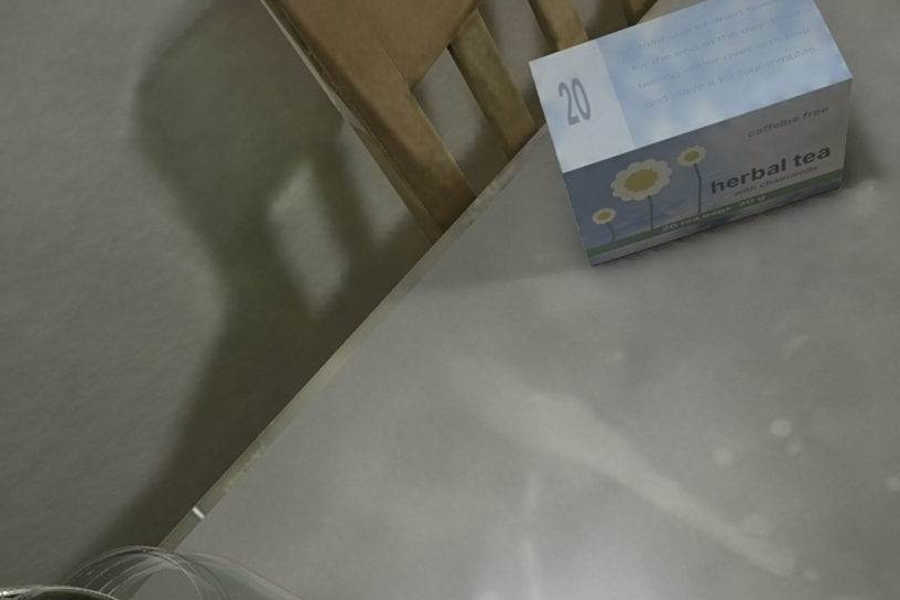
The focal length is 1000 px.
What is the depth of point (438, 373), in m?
0.498
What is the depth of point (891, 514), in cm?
41.9
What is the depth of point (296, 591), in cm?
46.7
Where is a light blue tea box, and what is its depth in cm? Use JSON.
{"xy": [627, 140], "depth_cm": 43.2}
